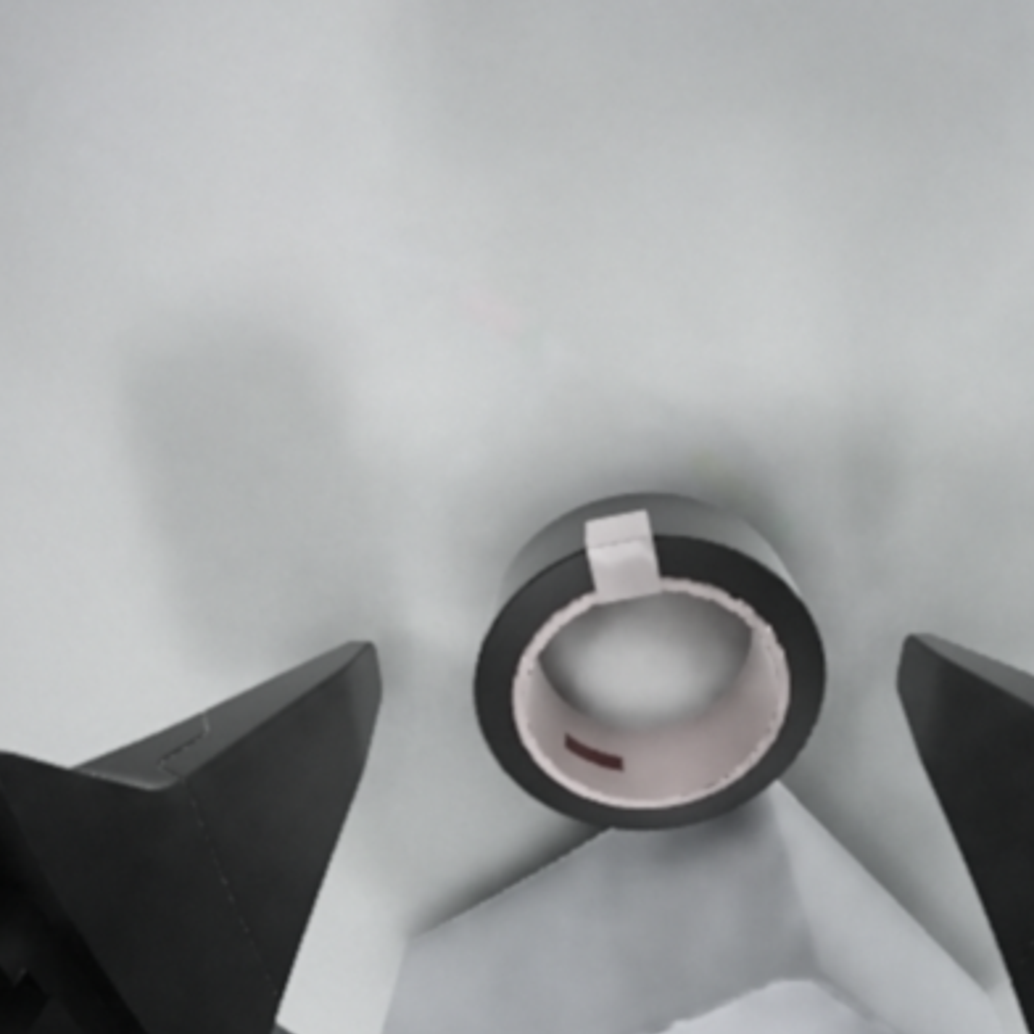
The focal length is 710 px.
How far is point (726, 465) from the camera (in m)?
0.110
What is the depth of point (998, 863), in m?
0.077
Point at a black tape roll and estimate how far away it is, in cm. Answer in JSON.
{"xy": [584, 552], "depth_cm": 9.5}
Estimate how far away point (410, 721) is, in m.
0.133
